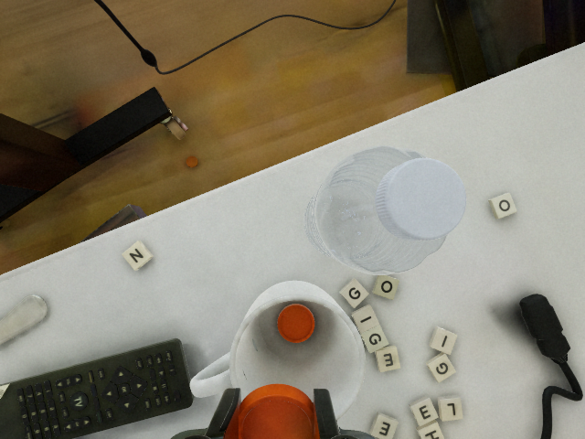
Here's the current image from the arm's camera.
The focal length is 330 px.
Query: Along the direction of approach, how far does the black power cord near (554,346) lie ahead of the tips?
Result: Close to 14.8 centimeters.
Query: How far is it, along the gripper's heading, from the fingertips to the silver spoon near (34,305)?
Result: Looks like 15.1 centimeters.
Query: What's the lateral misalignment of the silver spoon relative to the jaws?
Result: 22.0 centimeters left to line up with the silver spoon.
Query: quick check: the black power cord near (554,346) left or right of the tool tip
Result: Right, no doubt.
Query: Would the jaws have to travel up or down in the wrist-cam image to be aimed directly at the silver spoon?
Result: That's a move up.
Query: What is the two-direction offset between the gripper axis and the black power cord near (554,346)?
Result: To center the black power cord near (554,346) on the tool axis, the gripper moves 23.1 centimeters right and 1.9 centimeters down.
